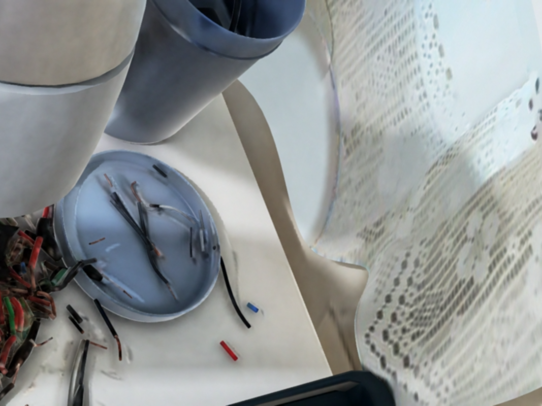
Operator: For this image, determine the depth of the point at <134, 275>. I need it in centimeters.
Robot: 101.0 cm
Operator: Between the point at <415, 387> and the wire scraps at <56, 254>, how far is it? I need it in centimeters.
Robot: 28.1 cm
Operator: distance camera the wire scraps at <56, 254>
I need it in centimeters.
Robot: 96.7 cm
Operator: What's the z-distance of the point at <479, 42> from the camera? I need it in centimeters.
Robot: 97.5 cm
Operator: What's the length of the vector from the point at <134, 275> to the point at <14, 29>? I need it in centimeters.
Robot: 63.0 cm
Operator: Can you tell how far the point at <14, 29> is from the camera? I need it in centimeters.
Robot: 39.0 cm
